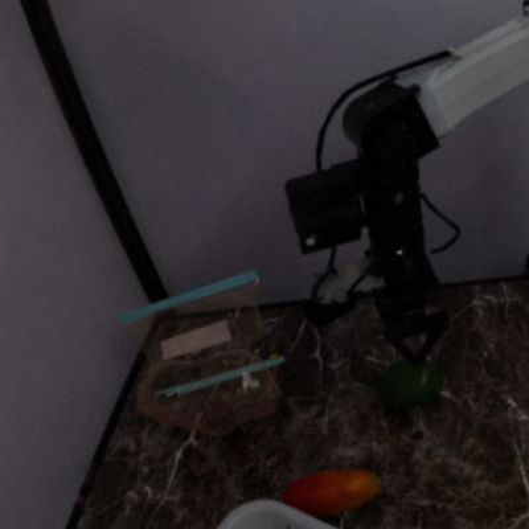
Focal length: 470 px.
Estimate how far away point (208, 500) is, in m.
0.563
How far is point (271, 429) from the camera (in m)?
0.633
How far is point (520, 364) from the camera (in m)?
0.611
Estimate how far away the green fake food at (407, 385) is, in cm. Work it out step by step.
Actual size ≈ 7.6 cm
Endpoints: (390, 403), (433, 361)
Size in pixels = √((433 - 390)² + (403 - 361)²) = 60 px
Distance = focal length · actual size / size in pixels = 470 · 7.6 / 60 = 59.5 cm
